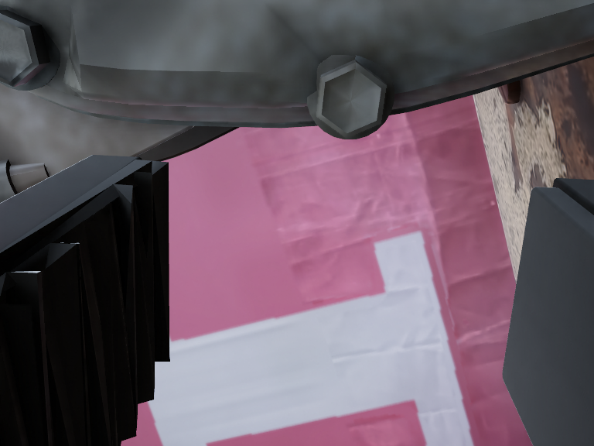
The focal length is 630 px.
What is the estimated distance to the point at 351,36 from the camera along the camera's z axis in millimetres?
106

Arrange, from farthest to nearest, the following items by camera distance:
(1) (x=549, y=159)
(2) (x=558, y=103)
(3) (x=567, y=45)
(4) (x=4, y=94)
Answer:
(1) (x=549, y=159) → (2) (x=558, y=103) → (4) (x=4, y=94) → (3) (x=567, y=45)

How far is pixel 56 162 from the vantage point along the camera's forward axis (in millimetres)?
149

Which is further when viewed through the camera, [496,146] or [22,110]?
[496,146]

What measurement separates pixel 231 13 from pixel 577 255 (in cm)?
6.8

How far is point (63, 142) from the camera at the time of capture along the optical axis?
0.484ft

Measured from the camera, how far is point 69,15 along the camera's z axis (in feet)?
0.351

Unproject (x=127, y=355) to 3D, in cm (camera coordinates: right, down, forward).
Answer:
(-1.8, 1.4, 6.8)

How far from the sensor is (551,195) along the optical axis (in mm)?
72

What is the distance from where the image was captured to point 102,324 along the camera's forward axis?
0.201 ft

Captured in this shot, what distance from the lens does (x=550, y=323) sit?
0.223ft

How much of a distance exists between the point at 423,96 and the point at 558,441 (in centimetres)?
6.9

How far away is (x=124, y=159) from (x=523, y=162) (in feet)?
1.273

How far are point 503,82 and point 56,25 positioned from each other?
0.270 ft

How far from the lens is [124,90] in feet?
0.361

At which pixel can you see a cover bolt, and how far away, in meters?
(356, 94), 0.106 meters

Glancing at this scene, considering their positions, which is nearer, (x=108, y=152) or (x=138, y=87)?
(x=138, y=87)

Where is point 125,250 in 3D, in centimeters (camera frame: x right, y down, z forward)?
(-1.8, 0.3, 6.5)
